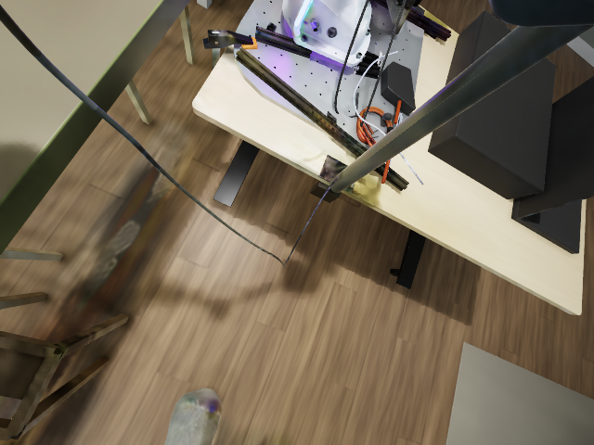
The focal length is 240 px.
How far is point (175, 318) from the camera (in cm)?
105.2
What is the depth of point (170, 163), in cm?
116.0
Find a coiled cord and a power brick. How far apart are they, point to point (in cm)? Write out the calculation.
Coiled cord: pixel (362, 138), depth ~ 57.3 cm
Power brick: pixel (396, 73), depth ~ 61.4 cm
Gap in the image plane ~ 20.3 cm
Depth gap = 61.4 - 57.3 = 4.1 cm
Total distance = sqrt(gap in the image plane**2 + depth gap**2) = sqrt(20.3**2 + 4.1**2) = 20.7 cm
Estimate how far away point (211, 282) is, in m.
1.118
